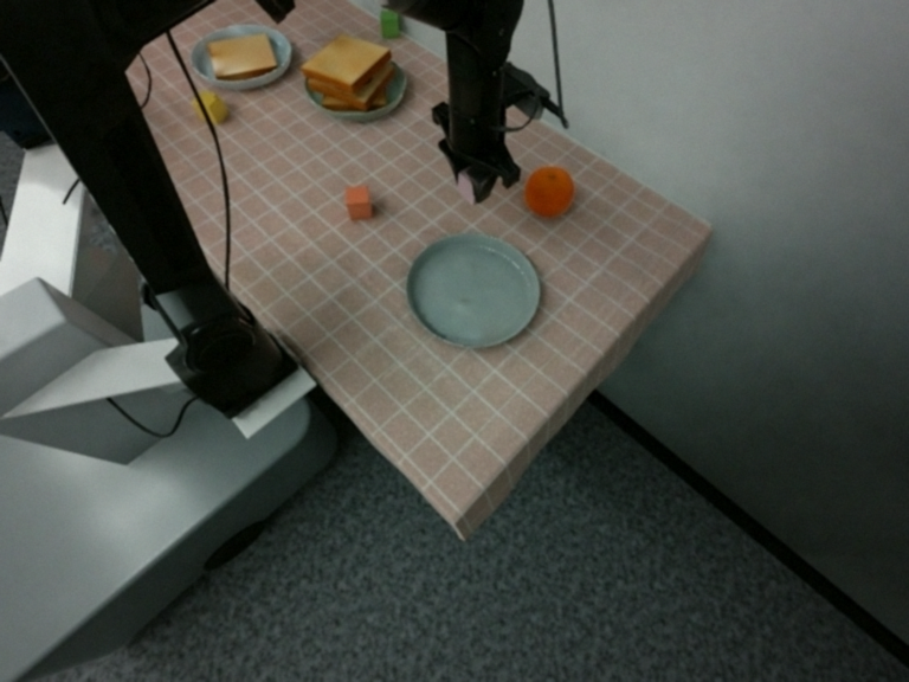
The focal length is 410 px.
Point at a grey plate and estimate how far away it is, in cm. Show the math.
Position in the image: (484, 295)
Edges: (428, 246), (515, 333)
Size in the image = sqrt((515 - 428)**2 + (333 - 246)**2) = 123 px
True size ~ 17.8 cm
Distance from the camera = focal length * true size / size in the image = 410 * 17.8 / 123 = 59.3 cm
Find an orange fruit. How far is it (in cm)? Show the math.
Position in the image: (556, 185)
Edges: (549, 165), (549, 217)
Size in the image = 217 - 165 = 52 px
True size ~ 7.4 cm
Distance from the camera = focal length * true size / size in the image = 410 * 7.4 / 52 = 58.3 cm
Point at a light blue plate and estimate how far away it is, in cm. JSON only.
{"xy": [199, 51], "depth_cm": 77.7}
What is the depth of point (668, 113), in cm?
59.3
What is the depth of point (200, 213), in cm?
62.1
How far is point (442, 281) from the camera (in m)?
0.58
